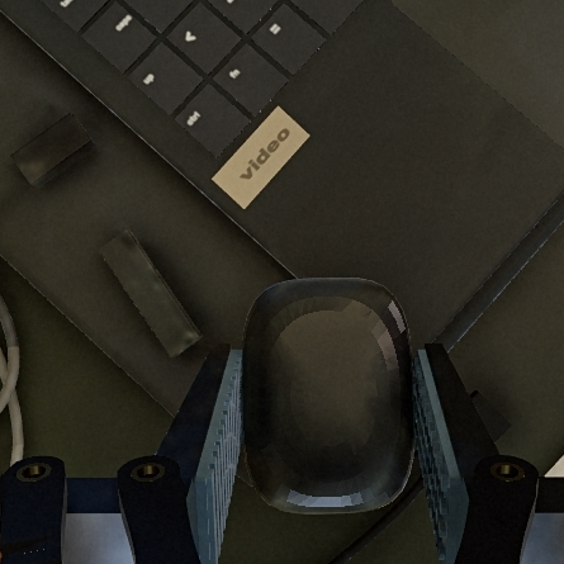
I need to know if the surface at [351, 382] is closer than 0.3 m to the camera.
Yes.
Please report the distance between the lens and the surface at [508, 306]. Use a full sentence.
The camera is separated from the surface at [508, 306] by 0.284 m.
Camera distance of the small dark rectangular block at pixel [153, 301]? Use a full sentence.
The distance between the lens and the small dark rectangular block at pixel [153, 301] is 0.260 m.
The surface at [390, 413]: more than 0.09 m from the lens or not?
Yes.
